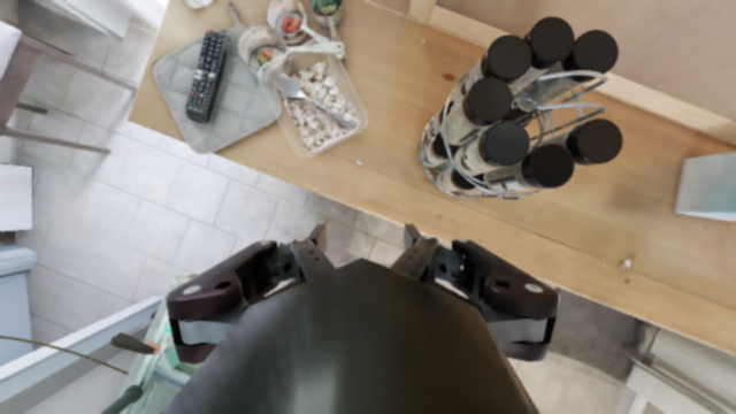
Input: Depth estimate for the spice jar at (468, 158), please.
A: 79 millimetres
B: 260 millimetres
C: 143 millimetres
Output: B
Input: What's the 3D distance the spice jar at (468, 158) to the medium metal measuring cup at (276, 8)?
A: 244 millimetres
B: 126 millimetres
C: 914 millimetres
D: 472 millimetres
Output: D
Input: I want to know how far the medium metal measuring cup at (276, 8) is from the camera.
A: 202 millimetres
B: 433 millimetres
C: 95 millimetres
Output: B
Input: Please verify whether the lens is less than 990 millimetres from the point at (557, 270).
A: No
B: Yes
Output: B
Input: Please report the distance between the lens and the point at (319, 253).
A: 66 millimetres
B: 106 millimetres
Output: B
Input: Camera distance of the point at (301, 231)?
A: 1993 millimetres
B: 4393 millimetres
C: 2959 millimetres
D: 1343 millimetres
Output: D
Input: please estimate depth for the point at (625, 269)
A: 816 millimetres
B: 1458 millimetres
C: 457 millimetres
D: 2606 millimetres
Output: C
